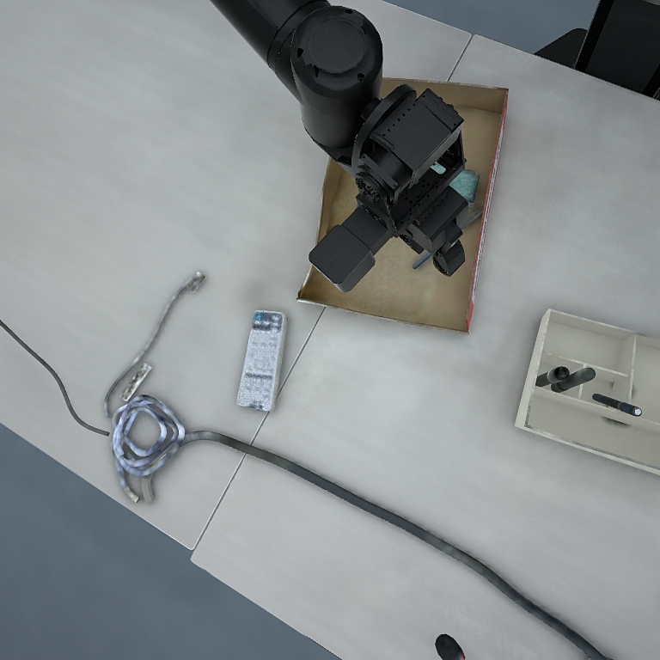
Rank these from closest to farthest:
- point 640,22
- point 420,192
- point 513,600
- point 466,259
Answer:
point 420,192
point 513,600
point 466,259
point 640,22

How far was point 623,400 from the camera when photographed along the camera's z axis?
725 millimetres

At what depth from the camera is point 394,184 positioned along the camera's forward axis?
50.0 centimetres

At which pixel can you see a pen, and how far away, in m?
[598, 398], 0.766 m

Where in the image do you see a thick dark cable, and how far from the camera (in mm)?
(452, 549), 780 mm

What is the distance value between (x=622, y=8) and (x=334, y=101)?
26.15 inches

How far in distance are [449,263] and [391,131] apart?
220 millimetres

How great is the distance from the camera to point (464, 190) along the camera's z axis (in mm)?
838

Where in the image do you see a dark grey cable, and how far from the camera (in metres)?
(91, 429), 0.896 metres

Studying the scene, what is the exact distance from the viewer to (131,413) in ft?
2.85

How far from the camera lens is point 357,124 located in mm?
544

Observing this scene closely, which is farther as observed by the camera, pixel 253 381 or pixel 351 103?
pixel 253 381

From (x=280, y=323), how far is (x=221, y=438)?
182mm

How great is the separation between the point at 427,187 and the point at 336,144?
0.318ft

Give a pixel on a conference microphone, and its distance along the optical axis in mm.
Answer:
(446, 651), 681 mm

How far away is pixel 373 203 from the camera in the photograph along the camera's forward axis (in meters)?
0.55

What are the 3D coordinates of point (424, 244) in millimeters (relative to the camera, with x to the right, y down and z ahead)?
(98, -89, 629)

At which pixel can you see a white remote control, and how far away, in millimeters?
[271, 331], 858 millimeters

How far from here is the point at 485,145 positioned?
2.880 ft

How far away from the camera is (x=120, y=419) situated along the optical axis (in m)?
0.87

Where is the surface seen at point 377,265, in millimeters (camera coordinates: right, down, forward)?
(69, -93, 872)

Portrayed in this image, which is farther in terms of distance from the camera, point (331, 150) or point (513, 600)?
point (513, 600)
